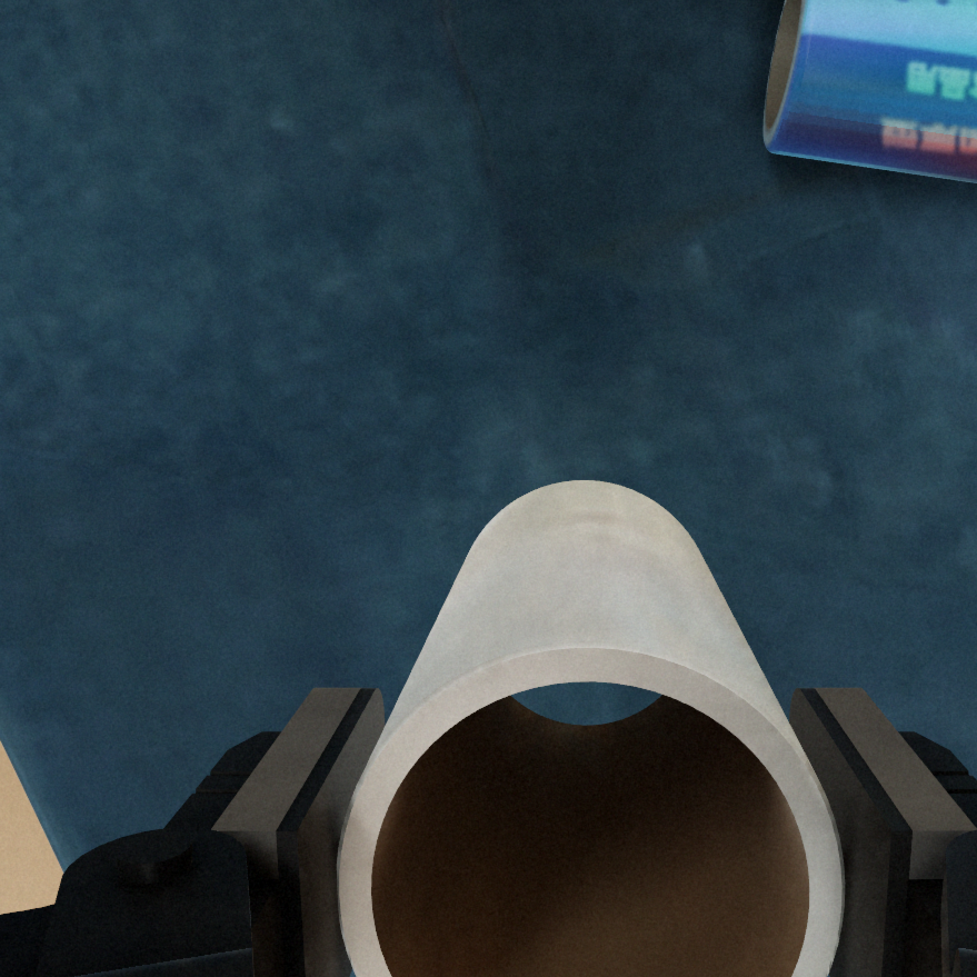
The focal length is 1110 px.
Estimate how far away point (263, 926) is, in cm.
8.1
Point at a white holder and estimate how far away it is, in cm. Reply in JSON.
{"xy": [510, 856], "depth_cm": 14.2}
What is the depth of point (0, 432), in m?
0.31
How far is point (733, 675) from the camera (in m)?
0.10
